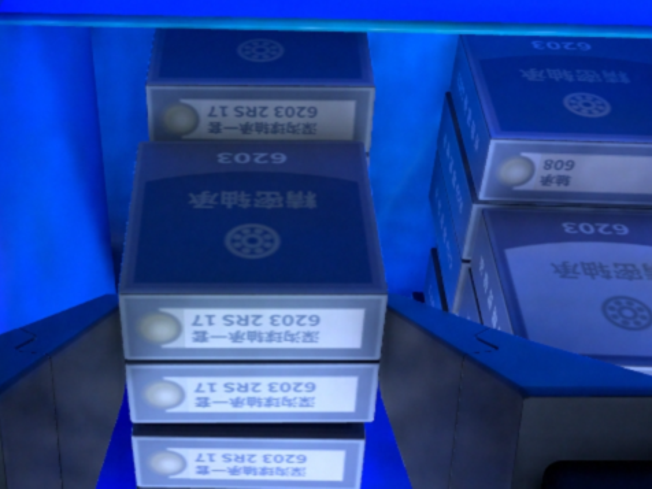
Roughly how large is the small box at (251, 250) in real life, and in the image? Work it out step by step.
True size: about 4.5 cm
Endpoints: (123, 250), (382, 250)
Size in pixels = 382 - 123 = 259 px
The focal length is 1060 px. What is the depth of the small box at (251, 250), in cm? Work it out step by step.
Distance = focal length * true size / size in pixels = 1060 * 4.5 / 259 = 18.4 cm
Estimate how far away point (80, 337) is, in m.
0.154
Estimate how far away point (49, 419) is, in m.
0.141
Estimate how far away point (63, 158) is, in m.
0.231
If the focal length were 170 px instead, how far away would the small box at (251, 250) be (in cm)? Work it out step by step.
Distance = focal length * true size / size in pixels = 170 * 4.5 / 259 = 3.0 cm
